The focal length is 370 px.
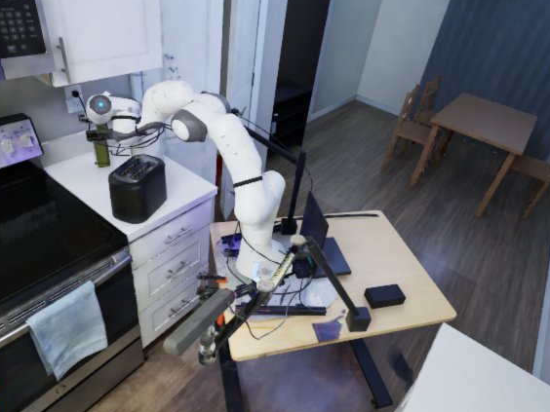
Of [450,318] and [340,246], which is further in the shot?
[340,246]

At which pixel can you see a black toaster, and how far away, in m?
[140,191], 1.419 m

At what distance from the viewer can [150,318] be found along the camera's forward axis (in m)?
1.863

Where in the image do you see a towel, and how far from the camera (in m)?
(59, 329), 1.291 m

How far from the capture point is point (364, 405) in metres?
1.955

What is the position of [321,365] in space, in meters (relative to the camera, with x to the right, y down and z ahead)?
(0.263, 0.903, 2.104)

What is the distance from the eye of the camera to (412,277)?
158.9cm

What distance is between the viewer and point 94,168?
176.5cm

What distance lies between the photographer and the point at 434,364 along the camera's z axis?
3.817ft

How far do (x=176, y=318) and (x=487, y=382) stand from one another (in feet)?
4.985

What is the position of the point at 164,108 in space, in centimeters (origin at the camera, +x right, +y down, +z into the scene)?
(-35.7, -31.5, 120.3)

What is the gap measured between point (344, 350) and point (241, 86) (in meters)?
1.778

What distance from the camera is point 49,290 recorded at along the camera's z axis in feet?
4.173

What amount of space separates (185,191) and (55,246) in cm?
56.1

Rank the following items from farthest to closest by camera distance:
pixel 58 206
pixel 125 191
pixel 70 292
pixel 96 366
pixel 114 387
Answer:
pixel 114 387, pixel 96 366, pixel 58 206, pixel 125 191, pixel 70 292

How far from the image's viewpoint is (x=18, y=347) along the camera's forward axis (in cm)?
128.1

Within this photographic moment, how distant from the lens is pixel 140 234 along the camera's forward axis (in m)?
1.500

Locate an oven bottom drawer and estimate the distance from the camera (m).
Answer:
[117,369], 1.811 m

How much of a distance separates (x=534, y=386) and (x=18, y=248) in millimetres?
1772

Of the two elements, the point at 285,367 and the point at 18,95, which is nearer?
the point at 18,95
